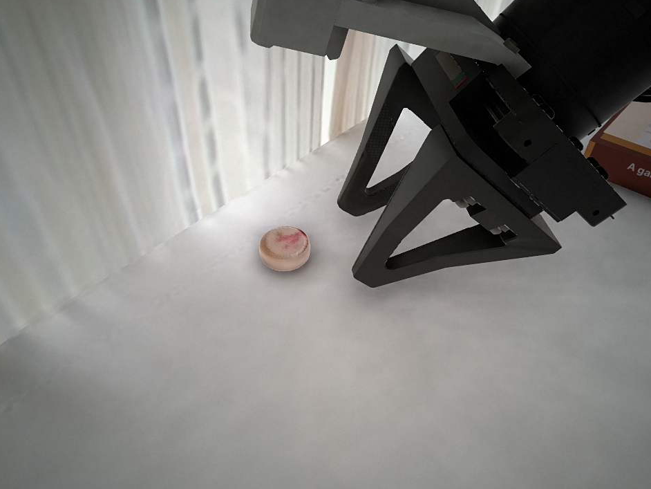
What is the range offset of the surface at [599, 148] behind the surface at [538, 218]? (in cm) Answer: By about 11.0 centimeters.
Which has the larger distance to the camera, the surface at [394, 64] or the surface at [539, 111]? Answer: The farther one is the surface at [394, 64].
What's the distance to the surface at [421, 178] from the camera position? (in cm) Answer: Somewhere near 17.1 centimeters.
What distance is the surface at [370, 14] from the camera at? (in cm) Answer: 15.3 centimeters, roughly.
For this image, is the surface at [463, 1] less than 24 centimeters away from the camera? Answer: Yes.
